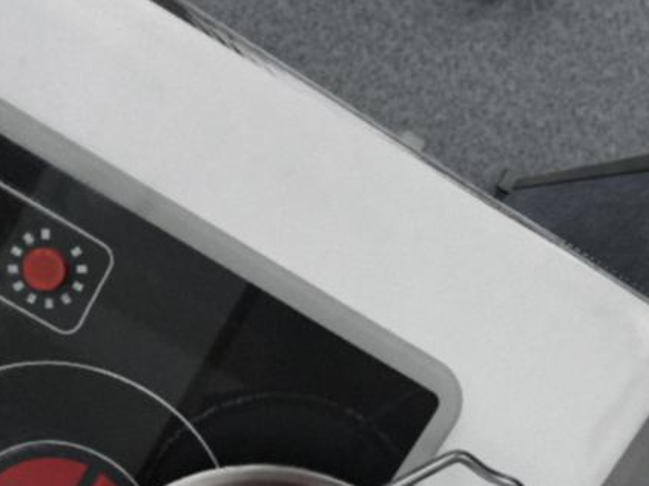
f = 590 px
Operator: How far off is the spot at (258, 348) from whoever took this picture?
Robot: 16.5 cm
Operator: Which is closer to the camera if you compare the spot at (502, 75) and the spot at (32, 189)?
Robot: the spot at (32, 189)
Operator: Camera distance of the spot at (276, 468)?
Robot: 13.7 cm
